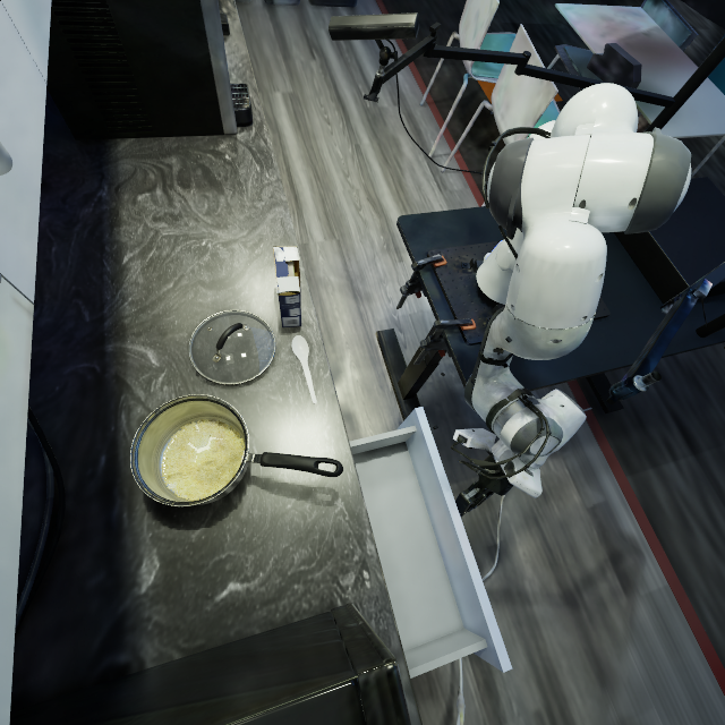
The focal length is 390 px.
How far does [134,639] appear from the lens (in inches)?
22.74

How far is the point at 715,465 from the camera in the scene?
6.055ft

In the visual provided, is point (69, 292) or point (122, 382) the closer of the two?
point (122, 382)

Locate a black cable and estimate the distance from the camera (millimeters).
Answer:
(32, 593), 574 millimeters

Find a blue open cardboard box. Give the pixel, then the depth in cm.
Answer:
(288, 298), 72.7 cm

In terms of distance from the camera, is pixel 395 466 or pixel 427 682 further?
pixel 427 682

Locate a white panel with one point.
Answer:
(32, 31)

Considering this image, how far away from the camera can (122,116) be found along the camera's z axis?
0.934 m

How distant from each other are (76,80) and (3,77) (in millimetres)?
741

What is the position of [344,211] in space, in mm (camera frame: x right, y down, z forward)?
(-98, -845, 2167)

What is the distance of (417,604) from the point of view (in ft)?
2.645

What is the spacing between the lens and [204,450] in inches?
27.29

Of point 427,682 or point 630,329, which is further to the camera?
point 427,682

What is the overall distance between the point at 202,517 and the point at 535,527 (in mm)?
1422

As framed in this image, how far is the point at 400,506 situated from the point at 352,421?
2.624 feet

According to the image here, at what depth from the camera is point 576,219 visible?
1.476ft

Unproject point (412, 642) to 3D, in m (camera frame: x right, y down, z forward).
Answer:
(0.101, 0.562, 0.777)

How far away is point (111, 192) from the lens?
2.991ft

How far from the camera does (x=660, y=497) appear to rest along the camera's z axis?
5.692 feet

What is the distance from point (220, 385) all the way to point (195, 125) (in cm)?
71.4

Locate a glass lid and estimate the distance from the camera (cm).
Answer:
[252, 346], 77.6 cm

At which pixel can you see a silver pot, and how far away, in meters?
(176, 410), 0.657 meters
